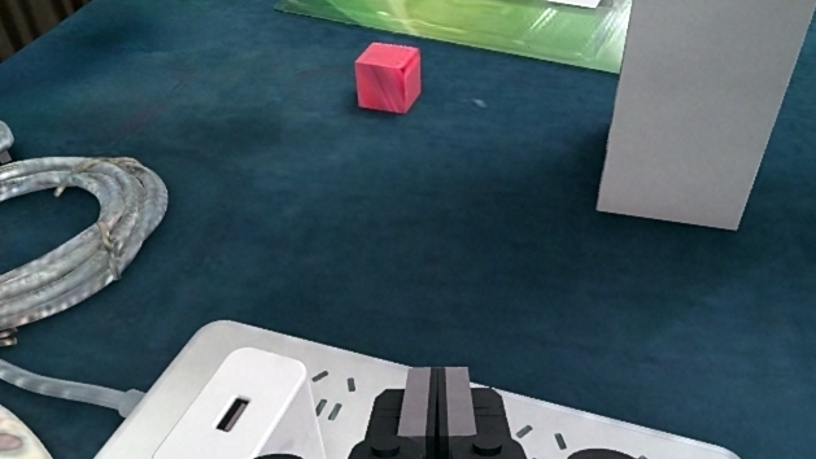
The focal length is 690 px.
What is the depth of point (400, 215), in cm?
40.6
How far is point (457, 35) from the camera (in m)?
0.585
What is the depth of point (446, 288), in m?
0.360
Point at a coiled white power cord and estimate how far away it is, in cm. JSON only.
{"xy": [20, 293], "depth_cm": 33.5}
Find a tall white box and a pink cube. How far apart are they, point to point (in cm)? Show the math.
Tall white box: pixel (693, 129), depth: about 36.0 cm
Pink cube: pixel (398, 78), depth: about 47.6 cm
Gap across the image: about 17.2 cm
Depth gap = 47.6 - 36.0 = 11.6 cm
Distance = sqrt(gap across the image^2 + depth gap^2) = sqrt(17.2^2 + 11.6^2) = 20.7 cm
